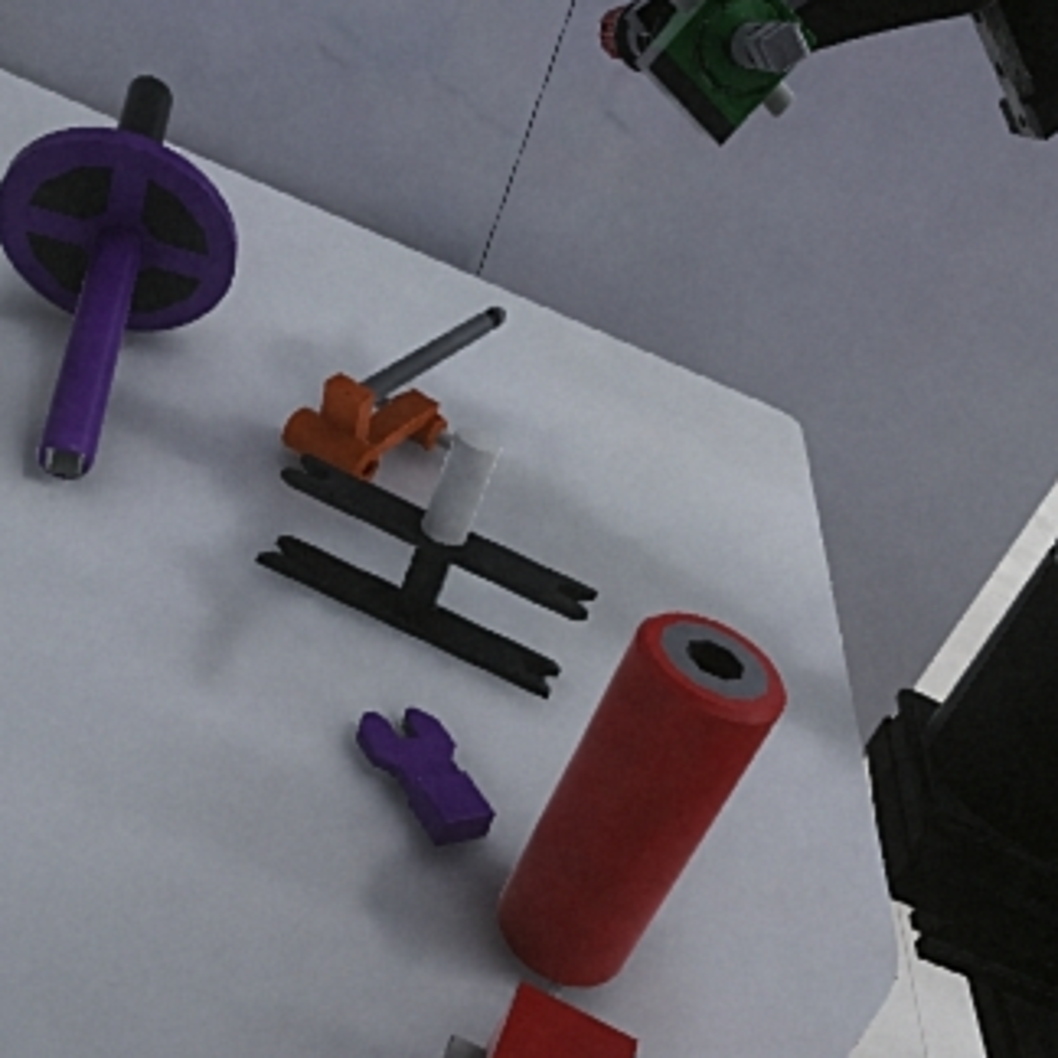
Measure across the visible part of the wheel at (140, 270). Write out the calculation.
Actual size: about 6.8 cm
Edge pixels: (36, 290), (237, 253)
Apparent size = sqrt((237 - 36)^2 + (290 - 253)^2) = 204 px
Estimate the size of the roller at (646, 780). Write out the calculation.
Actual size: about 7.9 cm
Edge pixels: (537, 972), (732, 630)
Apparent size = sqrt((732 - 537)^2 + (972 - 630)^2) = 394 px
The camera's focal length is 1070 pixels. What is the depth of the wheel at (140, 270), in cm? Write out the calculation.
Depth = focal length * actual size / apparent size = 1070 * 6.8 / 204 = 35.7 cm
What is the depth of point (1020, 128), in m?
0.289
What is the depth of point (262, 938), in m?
0.199
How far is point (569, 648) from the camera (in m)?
0.320
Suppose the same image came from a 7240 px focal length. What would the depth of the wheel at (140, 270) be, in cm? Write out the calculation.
Depth = focal length * actual size / apparent size = 7240 * 6.8 / 204 = 241.3 cm
